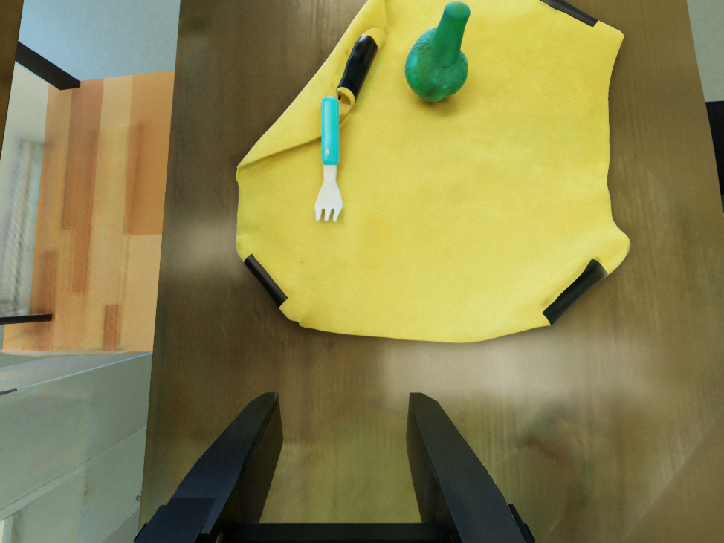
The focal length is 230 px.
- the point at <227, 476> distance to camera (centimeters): 6.1
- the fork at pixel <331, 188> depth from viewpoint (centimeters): 18.5
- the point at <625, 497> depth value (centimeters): 15.7
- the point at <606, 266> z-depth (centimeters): 15.5
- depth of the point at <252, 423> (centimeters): 7.7
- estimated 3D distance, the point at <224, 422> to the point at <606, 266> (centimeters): 30.4
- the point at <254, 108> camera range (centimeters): 20.3
